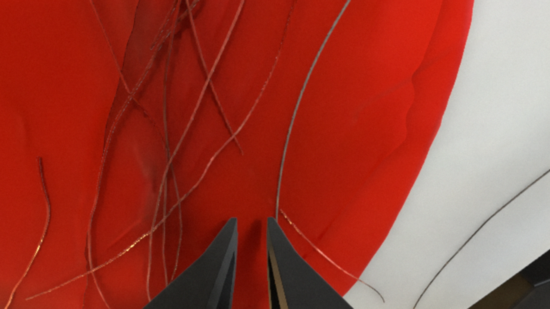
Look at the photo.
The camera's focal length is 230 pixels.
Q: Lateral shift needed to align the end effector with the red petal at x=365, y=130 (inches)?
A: 2.2 inches to the right
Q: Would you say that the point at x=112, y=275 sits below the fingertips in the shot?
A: yes
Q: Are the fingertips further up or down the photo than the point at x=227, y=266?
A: up
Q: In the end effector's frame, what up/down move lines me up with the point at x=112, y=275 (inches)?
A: 2.1 inches down
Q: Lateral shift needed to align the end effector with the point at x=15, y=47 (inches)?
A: 3.3 inches to the left
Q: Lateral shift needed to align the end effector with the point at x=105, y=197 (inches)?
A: 3.0 inches to the left
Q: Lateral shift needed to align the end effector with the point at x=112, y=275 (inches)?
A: 3.6 inches to the left
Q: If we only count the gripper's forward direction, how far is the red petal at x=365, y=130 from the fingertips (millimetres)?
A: 15 millimetres
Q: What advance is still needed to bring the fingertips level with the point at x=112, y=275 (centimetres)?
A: 1.7 centimetres
